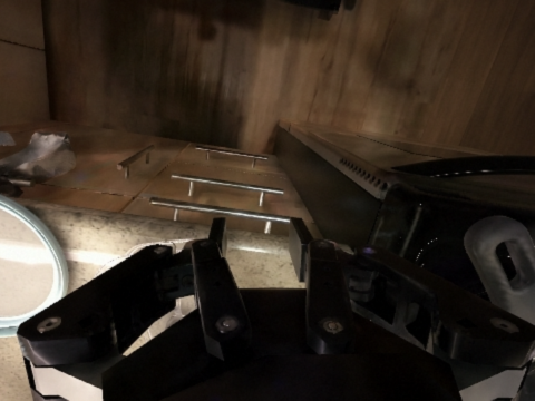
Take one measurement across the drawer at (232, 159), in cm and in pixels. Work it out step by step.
True size ≈ 31.2 cm
Opposite edges: (182, 151), (282, 167)
Size in the image = √((282 − 182)² + (167 − 151)²) = 101 px
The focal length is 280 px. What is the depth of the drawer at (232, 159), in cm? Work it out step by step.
Distance from the camera = focal length × true size ÷ size in the image = 280 × 31.2 ÷ 101 = 86.5 cm
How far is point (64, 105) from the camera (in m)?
1.07
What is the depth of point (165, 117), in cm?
109.1
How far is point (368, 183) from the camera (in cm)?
32.1
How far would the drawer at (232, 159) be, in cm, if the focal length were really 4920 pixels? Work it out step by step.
Distance from the camera = focal length × true size ÷ size in the image = 4920 × 31.2 ÷ 101 = 1519.8 cm
